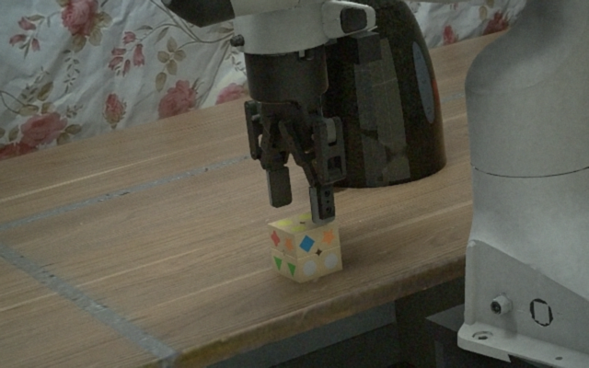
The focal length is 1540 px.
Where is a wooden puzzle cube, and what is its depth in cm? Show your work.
Location: (297, 261)
Edges: (270, 251), (339, 242)
Apparent size = √((339 − 270)² + (251 − 242)²) = 70 px
True size ≈ 6.9 cm
Distance from the camera = focal length × true size / apparent size = 1540 × 6.9 / 70 = 151.8 cm
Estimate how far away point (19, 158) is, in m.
2.00
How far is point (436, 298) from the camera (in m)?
3.18
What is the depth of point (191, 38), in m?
2.12
